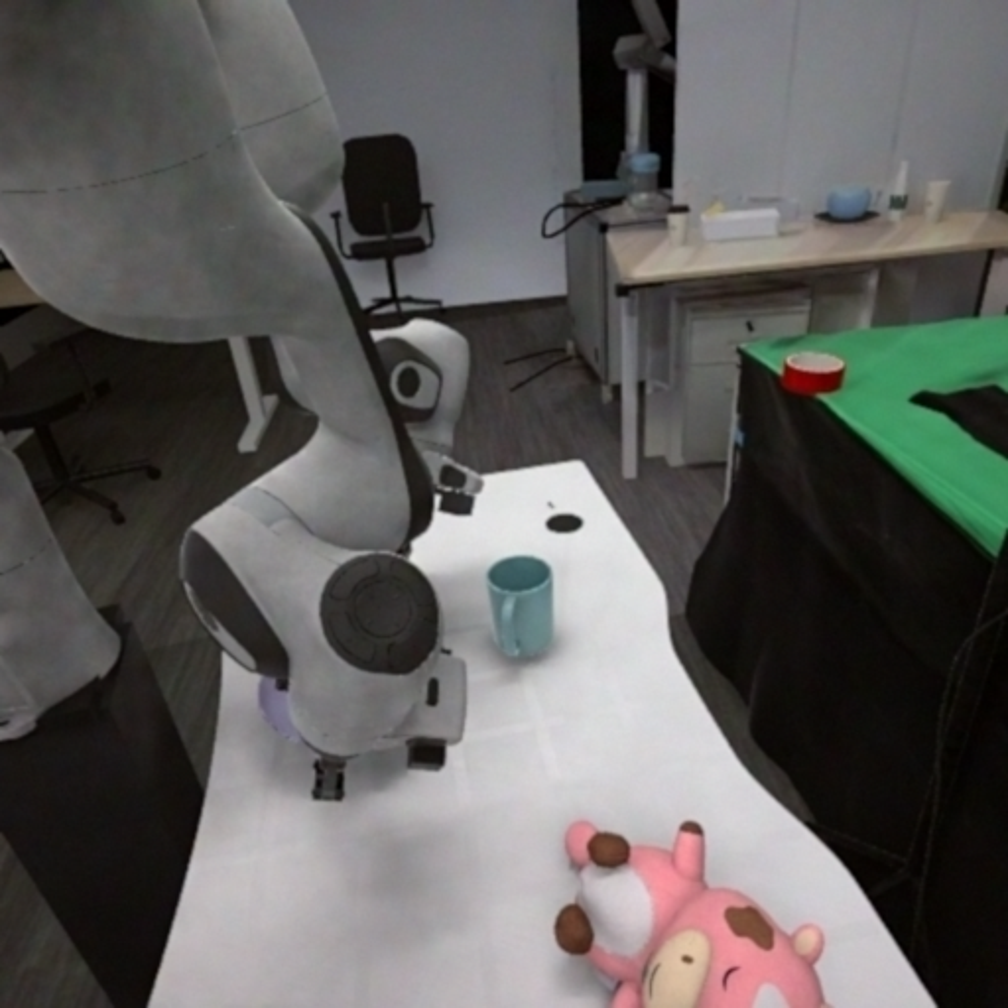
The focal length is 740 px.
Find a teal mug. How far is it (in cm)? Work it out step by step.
Location: (512, 621)
Endpoints: (518, 555), (523, 655)
Span in pixels = sqrt((523 - 518)^2 + (655 - 555)^2) = 100 px
True span ≈ 11.7 cm
Depth = focal length * true span / span in pixels = 740 * 11.7 / 100 = 86.6 cm
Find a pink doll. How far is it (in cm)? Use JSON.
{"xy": [666, 944], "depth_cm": 47.4}
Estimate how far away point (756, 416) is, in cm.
140.1
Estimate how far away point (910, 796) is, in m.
1.08
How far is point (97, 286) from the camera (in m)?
0.29
